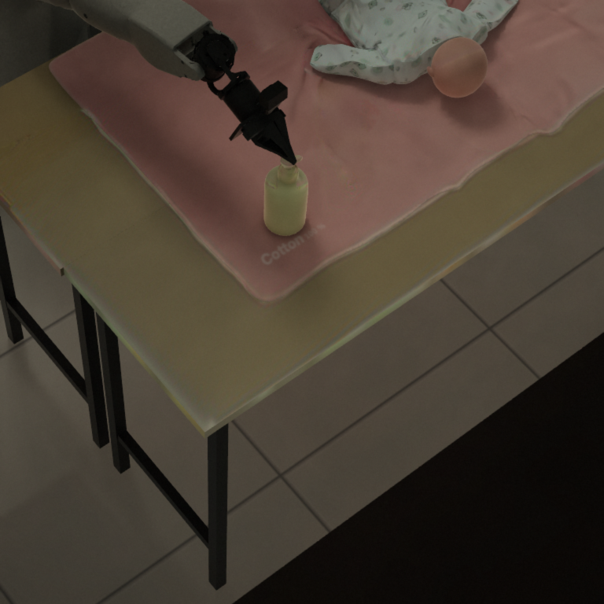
Could you tell me how far apart the pump bottle at 283,197 and the surface at 406,134 really are? Roughly is fine. Don't use digits.
Answer:
thirty-five centimetres
Estimate the camera's range to the surface at 178,192. Roughly is fine. Don't use digits.
Answer:
two hundred eighty-three centimetres
In the actual world, the surface at 323,218 is how far from the surface at 151,78? Roughly is fine. Don't use digits.
Answer:
forty-four centimetres
Is the surface at 151,78 at less than 130 centimetres from the camera? Write 1 for yes and 0 for no.
Answer:
0
In terms of depth, which comes first from the camera: the pump bottle at 283,197 or the surface at 1,307?
Answer:
the pump bottle at 283,197
At what distance from the camera does the surface at 296,1 appear? Roughly is fine. Don't use digits.
Answer:
three hundred nine centimetres
How far into the scene is the surface at 176,199, counting from the camera? Roughly is fine. Don't use digits.
Answer:
two hundred eighty-two centimetres
